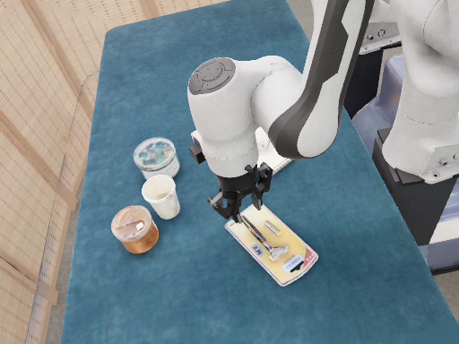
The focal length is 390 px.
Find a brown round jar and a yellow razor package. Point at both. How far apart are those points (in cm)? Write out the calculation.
Brown round jar: at (140, 245), depth ≈ 82.1 cm
Yellow razor package: at (264, 239), depth ≈ 79.4 cm
Difference across the image ≈ 26.0 cm
Depth difference = 82.1 - 79.4 = 2.7 cm
Total distance = √(difference across the image² + depth difference²) = √(26.0² + 2.7²) = 26.1 cm
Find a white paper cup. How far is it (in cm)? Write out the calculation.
Location: (159, 195)
Opposite edges: (149, 178), (178, 212)
Size in pixels = √((178 - 149)² + (212 - 178)²) = 45 px
Physical size ≈ 10.1 cm
Distance from the camera = focal length × physical size / size in pixels = 390 × 10.1 / 45 = 87.5 cm
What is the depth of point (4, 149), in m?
1.487
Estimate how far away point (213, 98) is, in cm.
51.5
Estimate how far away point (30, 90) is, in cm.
166.2
